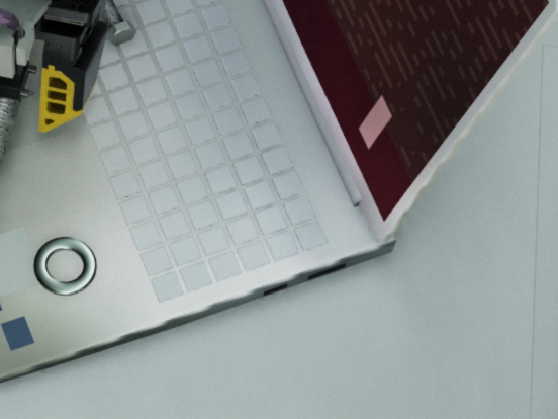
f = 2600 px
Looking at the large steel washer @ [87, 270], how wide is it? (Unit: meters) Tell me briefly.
About 0.04 m across.

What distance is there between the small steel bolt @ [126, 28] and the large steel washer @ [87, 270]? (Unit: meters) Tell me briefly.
Just about 0.16 m.

